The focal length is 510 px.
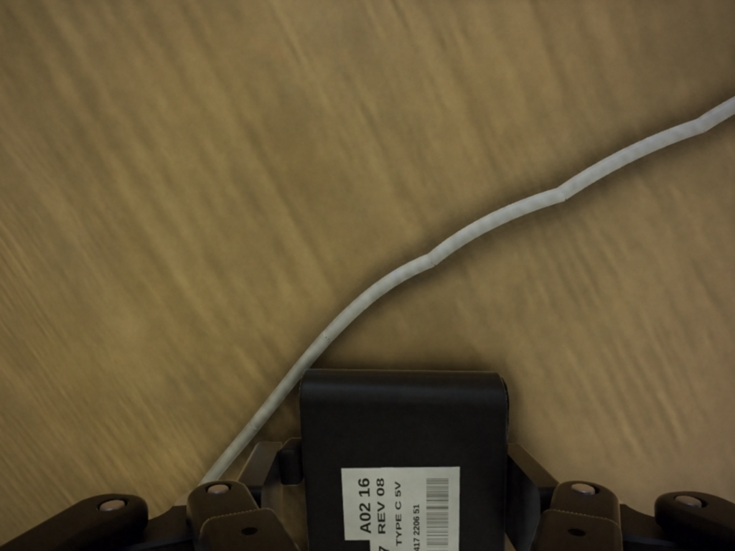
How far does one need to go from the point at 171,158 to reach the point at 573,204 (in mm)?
104

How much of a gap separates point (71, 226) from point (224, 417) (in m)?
0.07

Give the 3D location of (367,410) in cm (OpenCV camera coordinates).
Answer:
(0.0, 3.4, 13.0)

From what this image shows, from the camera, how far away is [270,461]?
12.7cm

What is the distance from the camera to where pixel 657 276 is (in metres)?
0.14

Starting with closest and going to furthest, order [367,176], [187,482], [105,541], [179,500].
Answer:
[105,541]
[179,500]
[367,176]
[187,482]

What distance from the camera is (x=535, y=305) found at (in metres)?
0.14

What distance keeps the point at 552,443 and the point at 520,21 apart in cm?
11.4

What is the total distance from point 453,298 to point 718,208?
0.233 feet

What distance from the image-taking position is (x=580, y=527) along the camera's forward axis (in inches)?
3.02

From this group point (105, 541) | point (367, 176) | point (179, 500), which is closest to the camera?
point (105, 541)

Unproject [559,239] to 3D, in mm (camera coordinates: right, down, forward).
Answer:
(50, -9, 134)

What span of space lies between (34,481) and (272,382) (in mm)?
82

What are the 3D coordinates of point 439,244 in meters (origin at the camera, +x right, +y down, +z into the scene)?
(0.019, -0.008, 0.135)

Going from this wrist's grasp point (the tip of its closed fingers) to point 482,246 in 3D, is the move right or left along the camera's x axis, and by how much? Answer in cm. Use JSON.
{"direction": "right", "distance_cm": 2.4}

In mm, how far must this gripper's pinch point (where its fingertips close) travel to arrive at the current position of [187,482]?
62

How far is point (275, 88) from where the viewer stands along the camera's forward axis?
12.7 cm

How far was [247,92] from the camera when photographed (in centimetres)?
12.7

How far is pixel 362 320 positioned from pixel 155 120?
7.5 cm

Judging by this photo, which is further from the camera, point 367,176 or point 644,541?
point 367,176

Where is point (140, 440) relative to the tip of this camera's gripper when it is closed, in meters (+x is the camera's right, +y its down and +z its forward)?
(-0.074, -0.009, 0.001)

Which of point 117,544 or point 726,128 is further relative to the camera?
point 726,128

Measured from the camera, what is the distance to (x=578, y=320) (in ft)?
0.46

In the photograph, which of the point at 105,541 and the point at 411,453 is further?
the point at 411,453

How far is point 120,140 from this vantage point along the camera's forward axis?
0.13 m

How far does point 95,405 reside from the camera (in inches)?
5.90
